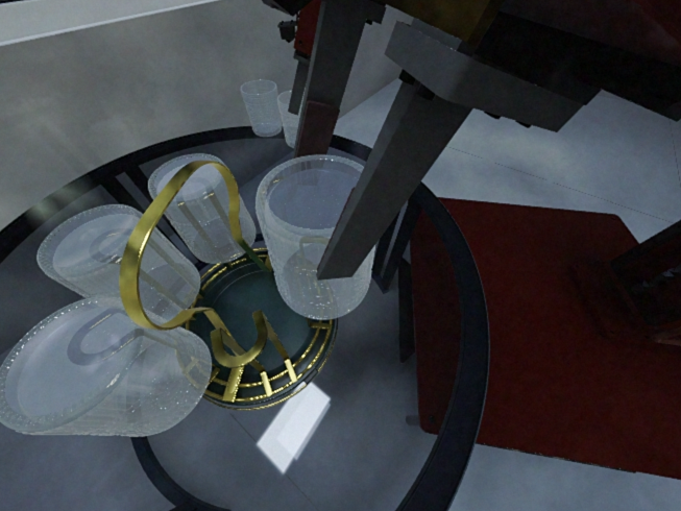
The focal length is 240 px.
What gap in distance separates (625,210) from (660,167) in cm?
48.6

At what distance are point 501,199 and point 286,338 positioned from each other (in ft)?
3.846

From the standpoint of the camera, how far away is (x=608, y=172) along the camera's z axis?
4.049 ft

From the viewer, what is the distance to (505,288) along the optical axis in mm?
554

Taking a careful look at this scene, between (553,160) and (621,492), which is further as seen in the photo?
(553,160)

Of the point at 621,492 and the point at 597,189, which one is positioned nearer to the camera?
the point at 621,492

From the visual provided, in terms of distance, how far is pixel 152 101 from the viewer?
666 mm

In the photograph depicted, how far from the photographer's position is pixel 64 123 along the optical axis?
0.544 m

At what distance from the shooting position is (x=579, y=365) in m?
0.471

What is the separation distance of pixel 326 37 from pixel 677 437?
0.726 m

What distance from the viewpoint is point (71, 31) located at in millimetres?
485

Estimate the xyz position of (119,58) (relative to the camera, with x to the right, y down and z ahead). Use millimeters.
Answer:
(-563, -498, 566)

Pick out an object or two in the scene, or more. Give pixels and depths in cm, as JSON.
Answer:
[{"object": "clear drinking glass", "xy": [87, 355], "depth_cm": 13.0}, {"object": "gold cup rack", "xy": [266, 336], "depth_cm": 14.6}]

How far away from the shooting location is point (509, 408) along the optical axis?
428mm

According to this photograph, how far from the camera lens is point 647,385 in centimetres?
45.8

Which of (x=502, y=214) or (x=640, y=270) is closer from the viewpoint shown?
(x=640, y=270)

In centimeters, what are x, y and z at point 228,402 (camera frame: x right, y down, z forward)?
(-11.6, 14.9, 24.9)

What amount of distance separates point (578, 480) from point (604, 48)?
2.975 feet
